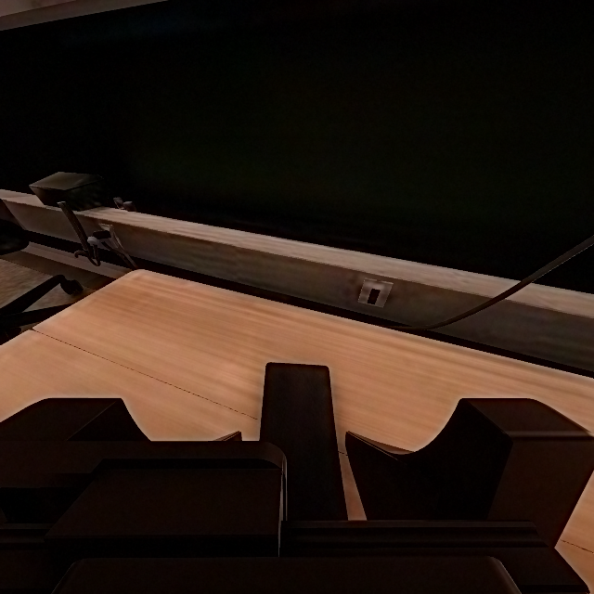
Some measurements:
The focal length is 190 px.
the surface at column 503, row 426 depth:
1.5 inches.
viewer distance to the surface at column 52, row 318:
9.7 inches.
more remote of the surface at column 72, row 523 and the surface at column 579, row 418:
The surface at column 579, row 418.
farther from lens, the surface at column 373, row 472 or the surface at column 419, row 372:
The surface at column 419, row 372.
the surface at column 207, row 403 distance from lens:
6.8 inches.
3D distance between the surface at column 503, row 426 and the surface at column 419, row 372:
7.4 inches.
